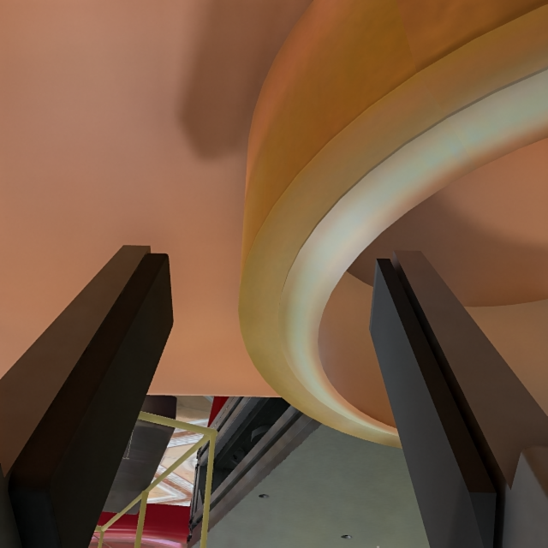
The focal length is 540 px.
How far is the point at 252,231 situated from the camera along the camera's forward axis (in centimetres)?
6.3

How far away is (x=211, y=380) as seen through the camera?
0.155 meters

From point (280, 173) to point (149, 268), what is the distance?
26 millimetres

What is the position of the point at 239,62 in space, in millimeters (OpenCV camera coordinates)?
(-5, -30, 76)

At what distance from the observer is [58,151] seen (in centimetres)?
9.0

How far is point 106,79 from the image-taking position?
0.079 meters

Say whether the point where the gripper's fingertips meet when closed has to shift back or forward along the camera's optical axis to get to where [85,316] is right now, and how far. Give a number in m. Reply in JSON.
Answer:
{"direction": "back", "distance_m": 0.022}

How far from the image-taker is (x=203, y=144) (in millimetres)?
87

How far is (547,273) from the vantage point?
10.9 cm

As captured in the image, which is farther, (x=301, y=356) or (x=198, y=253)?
(x=198, y=253)

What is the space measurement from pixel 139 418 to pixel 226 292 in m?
0.367

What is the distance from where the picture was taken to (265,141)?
6.7 centimetres

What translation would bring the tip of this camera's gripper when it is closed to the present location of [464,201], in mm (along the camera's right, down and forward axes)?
(34, -15, 12)

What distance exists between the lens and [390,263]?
0.077 metres

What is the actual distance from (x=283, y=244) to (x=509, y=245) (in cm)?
6.1

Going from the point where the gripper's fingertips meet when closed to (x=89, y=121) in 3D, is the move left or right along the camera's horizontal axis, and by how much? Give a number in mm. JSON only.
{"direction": "left", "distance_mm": 29}

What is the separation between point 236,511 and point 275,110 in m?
0.520

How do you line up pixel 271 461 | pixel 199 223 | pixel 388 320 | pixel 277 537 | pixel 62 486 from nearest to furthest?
pixel 62 486 < pixel 388 320 < pixel 199 223 < pixel 271 461 < pixel 277 537

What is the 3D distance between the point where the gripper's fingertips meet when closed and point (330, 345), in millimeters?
14

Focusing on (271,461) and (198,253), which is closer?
(198,253)

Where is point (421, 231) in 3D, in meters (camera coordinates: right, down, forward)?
(0.028, -0.008, 0.101)

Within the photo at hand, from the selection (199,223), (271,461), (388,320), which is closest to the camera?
(388,320)

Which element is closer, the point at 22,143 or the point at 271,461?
the point at 22,143

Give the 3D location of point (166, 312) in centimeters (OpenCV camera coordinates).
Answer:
(-1.6, 0.6, 7.9)

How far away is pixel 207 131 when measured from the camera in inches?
3.36

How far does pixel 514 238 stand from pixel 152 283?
0.069 m
